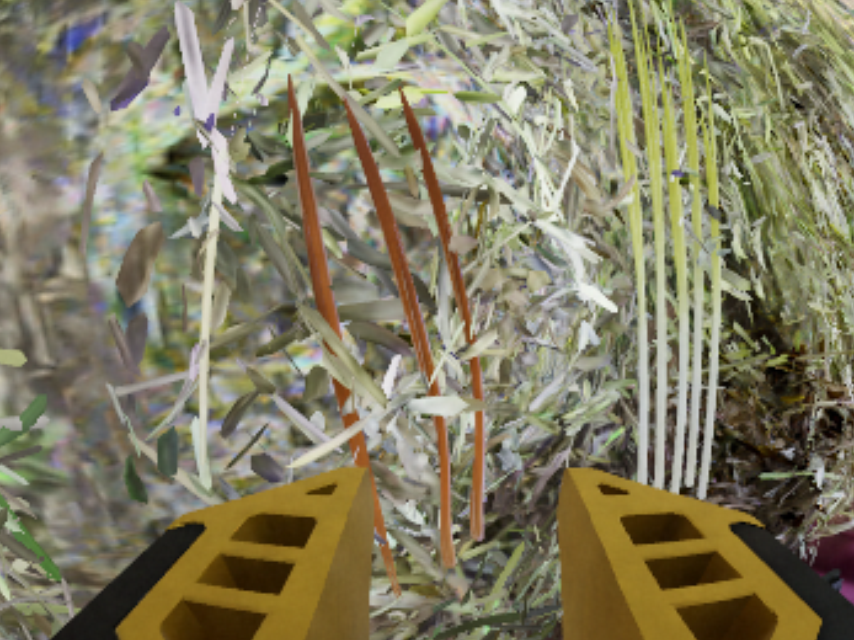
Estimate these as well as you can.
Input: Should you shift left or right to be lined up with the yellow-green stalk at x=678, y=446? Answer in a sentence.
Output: Compared with the jaws, the yellow-green stalk at x=678, y=446 is off to the right.
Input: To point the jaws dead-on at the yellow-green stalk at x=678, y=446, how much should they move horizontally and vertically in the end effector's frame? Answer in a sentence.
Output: The sideways and vertical offset from the gripper's axis to the yellow-green stalk at x=678, y=446 is 0.203 m right and 0.254 m down.
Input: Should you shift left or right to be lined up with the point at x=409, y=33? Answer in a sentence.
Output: Compared with the jaws, the point at x=409, y=33 is off to the left.
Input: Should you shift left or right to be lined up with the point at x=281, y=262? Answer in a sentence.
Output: Compared with the jaws, the point at x=281, y=262 is off to the left.
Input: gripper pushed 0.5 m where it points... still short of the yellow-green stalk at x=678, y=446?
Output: no
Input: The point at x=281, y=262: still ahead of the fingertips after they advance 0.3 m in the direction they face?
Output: no
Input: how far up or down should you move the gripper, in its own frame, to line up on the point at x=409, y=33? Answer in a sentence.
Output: The vertical component of the point at x=409, y=33's offset from the gripper axis, in the wrist image, is 0.084 m up.
